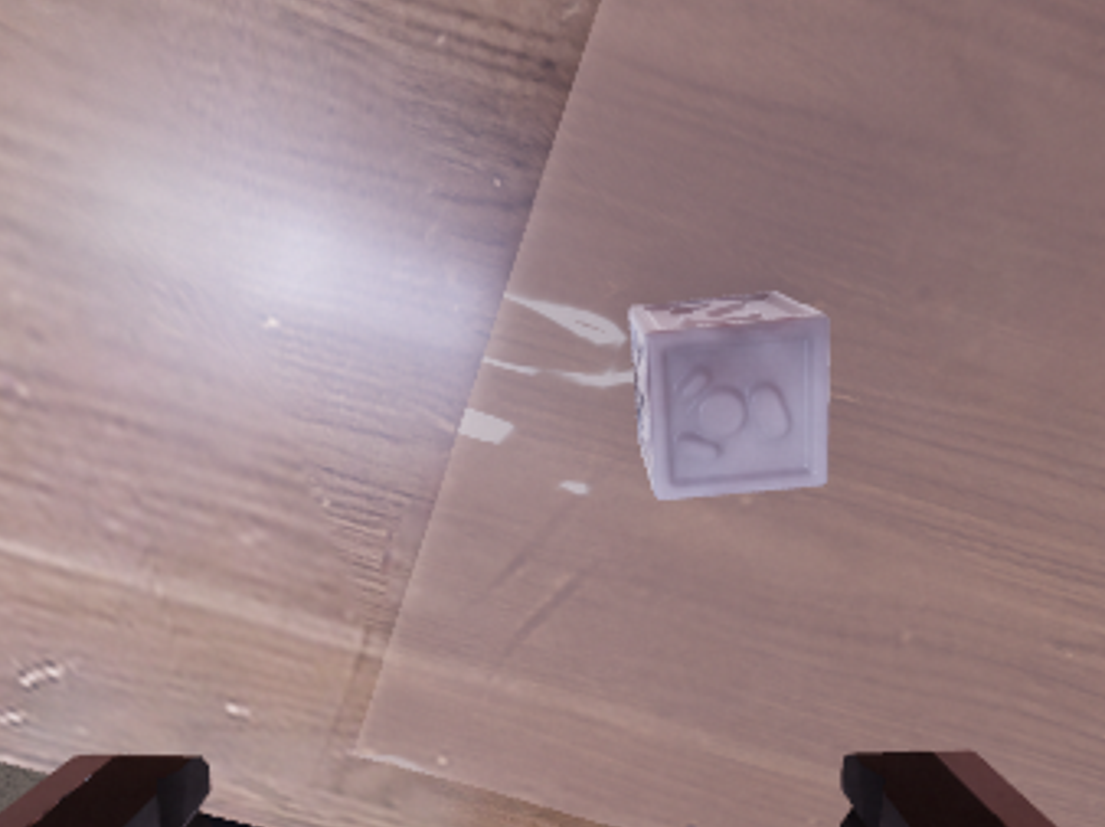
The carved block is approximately 5.9 cm in width.
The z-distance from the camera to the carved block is 20.3 cm.
